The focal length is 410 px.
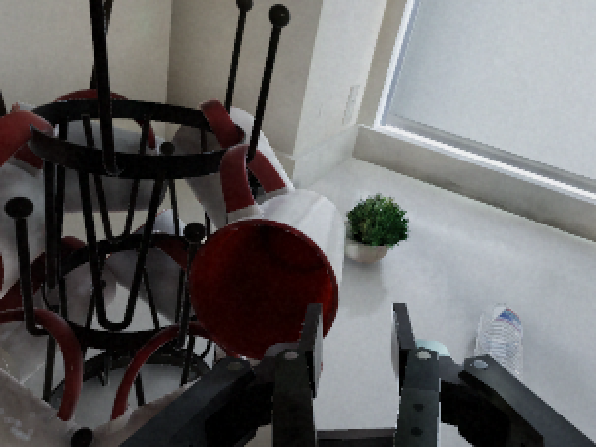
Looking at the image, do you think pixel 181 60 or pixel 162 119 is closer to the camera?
pixel 162 119

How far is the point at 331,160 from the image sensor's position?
1113 mm

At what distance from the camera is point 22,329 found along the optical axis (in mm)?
351

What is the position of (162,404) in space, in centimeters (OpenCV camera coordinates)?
(-8.3, 11.4, 28.7)

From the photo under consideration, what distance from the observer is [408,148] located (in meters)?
1.202

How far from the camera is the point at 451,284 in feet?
2.471

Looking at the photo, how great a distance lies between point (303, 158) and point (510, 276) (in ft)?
1.699

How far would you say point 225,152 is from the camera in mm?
265

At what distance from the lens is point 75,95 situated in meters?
0.322

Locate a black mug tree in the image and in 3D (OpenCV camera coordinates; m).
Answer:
[168,168], at (-0.071, -0.033, 0.243)

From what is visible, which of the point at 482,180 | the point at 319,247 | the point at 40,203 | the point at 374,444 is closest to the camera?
the point at 374,444

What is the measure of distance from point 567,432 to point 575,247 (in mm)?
1127

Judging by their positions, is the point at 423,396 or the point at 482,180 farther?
the point at 482,180

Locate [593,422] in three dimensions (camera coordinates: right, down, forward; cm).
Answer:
(40.5, 27.1, 52.0)

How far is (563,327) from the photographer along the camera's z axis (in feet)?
2.265

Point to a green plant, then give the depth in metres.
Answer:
(370,233), 0.715 metres

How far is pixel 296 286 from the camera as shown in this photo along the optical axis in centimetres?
32.3

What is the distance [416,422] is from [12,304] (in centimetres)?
33.1

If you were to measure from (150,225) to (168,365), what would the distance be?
312mm
